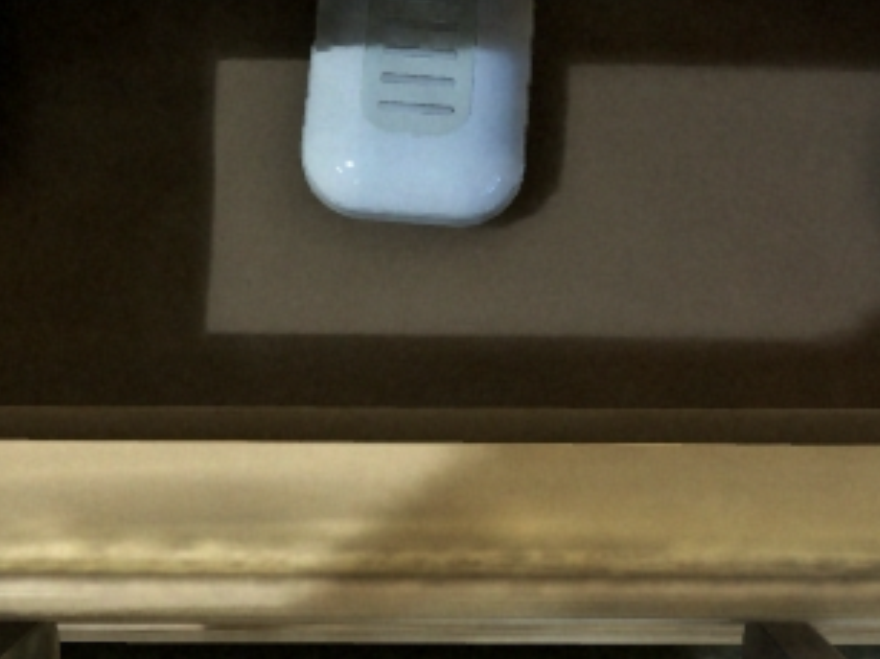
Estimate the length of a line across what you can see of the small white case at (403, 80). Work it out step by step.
Real size ≈ 4.5 cm
Endpoints: (308, 73), (529, 90)
Apparent size = √((529 - 308)² + (90 - 73)²) = 222 px
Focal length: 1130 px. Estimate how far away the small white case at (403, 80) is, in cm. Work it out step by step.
Distance = focal length · real size / apparent size = 1130 · 4.5 / 222 = 22.9 cm
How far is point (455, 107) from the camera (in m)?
0.221
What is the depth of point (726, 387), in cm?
23.3
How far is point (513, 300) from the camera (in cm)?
23.6
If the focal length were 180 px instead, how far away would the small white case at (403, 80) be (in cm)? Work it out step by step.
Distance = focal length · real size / apparent size = 180 · 4.5 / 222 = 3.6 cm
